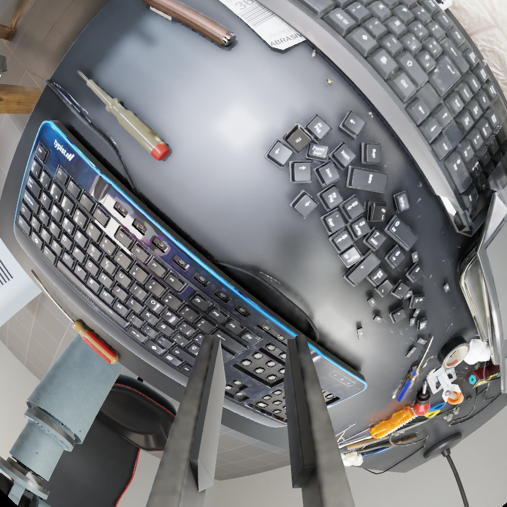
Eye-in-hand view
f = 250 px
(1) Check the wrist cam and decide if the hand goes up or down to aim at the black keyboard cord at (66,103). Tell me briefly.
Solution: In the picture, up.
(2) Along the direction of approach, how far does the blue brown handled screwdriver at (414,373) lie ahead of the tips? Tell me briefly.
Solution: 10.9cm more.
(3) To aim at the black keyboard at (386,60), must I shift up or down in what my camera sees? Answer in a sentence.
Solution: That's a move up.
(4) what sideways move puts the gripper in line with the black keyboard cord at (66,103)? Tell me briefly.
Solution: 17.8cm to the left or so.
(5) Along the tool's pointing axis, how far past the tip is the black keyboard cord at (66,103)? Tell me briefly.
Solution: Something like 11.6cm.
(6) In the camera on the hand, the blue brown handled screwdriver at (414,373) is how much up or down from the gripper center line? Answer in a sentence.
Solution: It's 17.5cm down.
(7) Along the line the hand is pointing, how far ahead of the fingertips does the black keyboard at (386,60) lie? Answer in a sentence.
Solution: The black keyboard at (386,60) is 10.2cm ahead.
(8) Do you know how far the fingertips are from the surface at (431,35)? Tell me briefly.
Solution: My estimate: 27.4cm.
